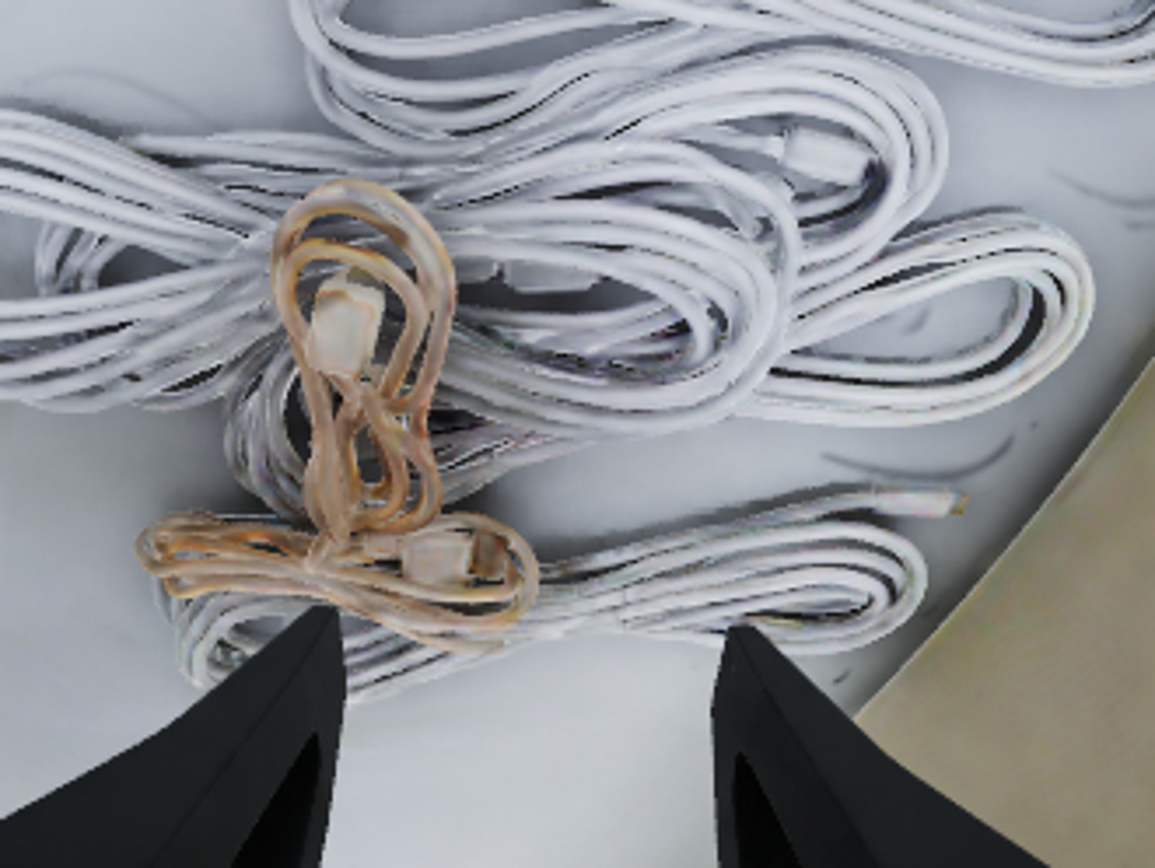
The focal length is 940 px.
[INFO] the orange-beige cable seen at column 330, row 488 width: 26 millimeters
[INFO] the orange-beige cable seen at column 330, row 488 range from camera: 179 millimeters
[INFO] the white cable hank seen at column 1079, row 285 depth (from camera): 171 millimeters
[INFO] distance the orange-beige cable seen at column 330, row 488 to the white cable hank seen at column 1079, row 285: 159 millimeters
